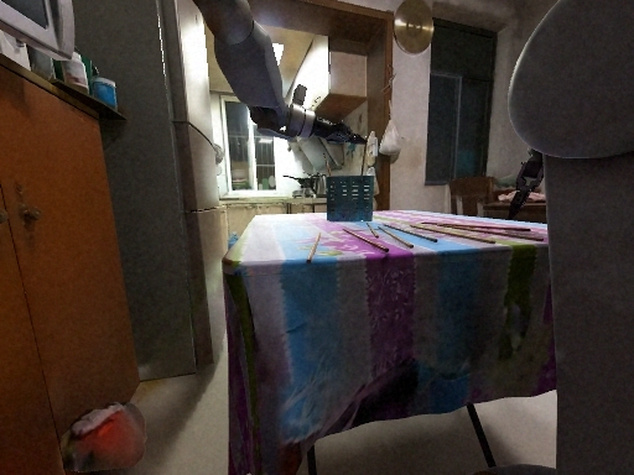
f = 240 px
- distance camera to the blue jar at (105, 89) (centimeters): 80.0
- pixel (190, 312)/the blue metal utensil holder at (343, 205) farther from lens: pixel (190, 312)
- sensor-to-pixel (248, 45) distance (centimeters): 41.0
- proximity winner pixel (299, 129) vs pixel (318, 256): pixel (318, 256)
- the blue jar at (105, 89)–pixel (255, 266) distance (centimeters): 93.4
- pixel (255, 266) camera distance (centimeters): 32.3
